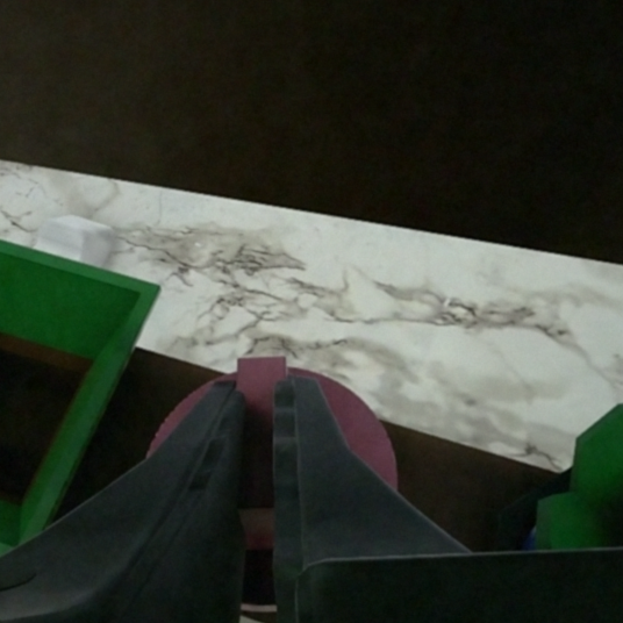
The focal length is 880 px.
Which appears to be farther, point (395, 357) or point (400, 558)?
point (395, 357)

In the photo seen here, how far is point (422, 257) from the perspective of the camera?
1.566 ft

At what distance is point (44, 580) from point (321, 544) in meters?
0.024

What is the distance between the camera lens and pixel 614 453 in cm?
13.5

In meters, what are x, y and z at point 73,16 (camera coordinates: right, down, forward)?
(-0.010, -0.012, 0.037)

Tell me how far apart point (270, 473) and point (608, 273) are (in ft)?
1.217

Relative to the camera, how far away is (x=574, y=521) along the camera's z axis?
13.2 centimetres

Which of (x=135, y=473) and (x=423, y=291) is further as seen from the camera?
(x=423, y=291)

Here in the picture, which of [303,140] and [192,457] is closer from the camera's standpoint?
[303,140]

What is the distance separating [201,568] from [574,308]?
385 millimetres

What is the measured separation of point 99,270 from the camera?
181 millimetres

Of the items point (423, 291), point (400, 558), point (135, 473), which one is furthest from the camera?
point (423, 291)

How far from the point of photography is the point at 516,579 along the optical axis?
0.112 ft

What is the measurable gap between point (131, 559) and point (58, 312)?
0.117 metres

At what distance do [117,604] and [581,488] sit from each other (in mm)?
88

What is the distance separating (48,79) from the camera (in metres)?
0.041

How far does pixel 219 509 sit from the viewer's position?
4.44 inches

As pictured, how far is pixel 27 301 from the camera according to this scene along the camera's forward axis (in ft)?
0.619

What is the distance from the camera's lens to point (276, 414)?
0.124 meters

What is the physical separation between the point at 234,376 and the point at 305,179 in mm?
123

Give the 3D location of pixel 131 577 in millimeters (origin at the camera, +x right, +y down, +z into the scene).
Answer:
(-15, 23, 75)

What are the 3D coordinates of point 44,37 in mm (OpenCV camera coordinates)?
(-12, -12, 39)

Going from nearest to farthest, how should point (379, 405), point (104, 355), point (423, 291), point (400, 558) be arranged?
point (400, 558) < point (104, 355) < point (379, 405) < point (423, 291)
